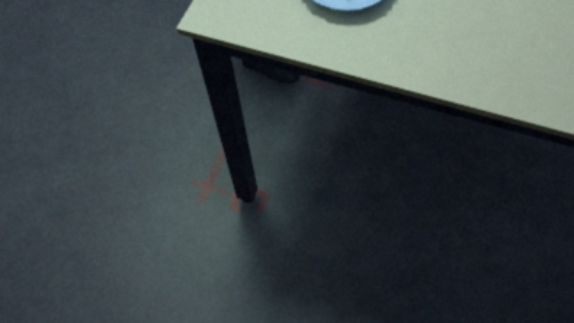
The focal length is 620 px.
Am I right that pixel x=563, y=122 is closer to the camera than pixel x=141, y=114, or not?
1: Yes 2: No
-> 1: Yes
Length of the straight line joining pixel x=28, y=175 and pixel x=529, y=146?
1: 1.52 meters 2: 0.74 meters 3: 0.36 meters
-> 1: 1.52 meters
Give me the direct distance from pixel x=563, y=122 to pixel x=419, y=186.
1: 0.83 meters 2: 0.39 meters 3: 0.19 meters
-> 1: 0.83 meters
Give the depth of pixel x=28, y=175 relative to the camera.
1: 0.65 meters 2: 1.11 meters 3: 1.89 meters
-> 3: 1.89 meters
